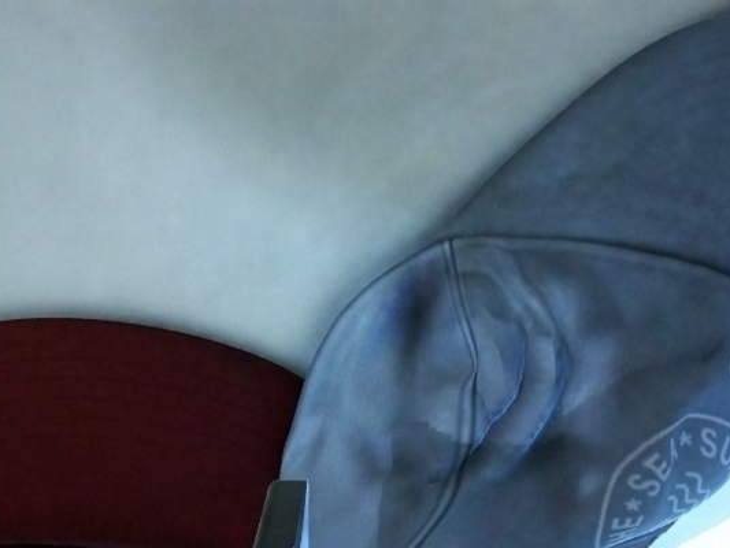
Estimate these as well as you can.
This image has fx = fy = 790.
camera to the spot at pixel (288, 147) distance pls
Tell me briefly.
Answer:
Depth: 0.213m.
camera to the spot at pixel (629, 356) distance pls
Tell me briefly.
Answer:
Depth: 0.209m.
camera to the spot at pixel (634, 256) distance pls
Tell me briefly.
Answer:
Depth: 0.210m.
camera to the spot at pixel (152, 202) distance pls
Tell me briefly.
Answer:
Depth: 0.215m.
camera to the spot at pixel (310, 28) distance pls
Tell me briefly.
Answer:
Depth: 0.197m.
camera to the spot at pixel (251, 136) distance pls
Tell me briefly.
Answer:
Depth: 0.210m.
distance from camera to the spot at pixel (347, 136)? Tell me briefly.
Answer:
0.215m, roughly.
